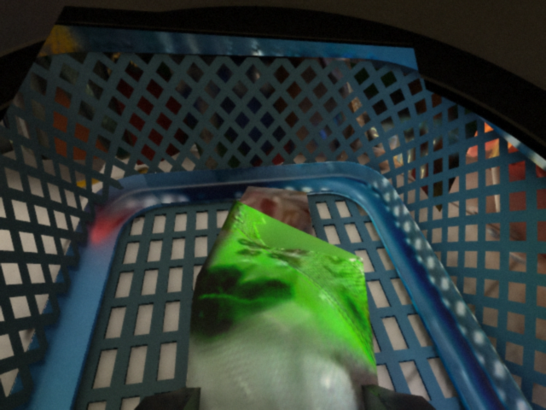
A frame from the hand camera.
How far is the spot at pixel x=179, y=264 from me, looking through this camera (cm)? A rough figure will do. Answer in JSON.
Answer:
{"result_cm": 24}
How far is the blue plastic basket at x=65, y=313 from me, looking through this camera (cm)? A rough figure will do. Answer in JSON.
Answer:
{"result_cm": 20}
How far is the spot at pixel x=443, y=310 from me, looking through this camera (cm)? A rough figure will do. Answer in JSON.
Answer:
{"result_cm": 21}
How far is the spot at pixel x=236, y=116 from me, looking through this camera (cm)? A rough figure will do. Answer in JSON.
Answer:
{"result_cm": 28}
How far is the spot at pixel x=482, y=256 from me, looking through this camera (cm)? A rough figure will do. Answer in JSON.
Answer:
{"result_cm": 20}
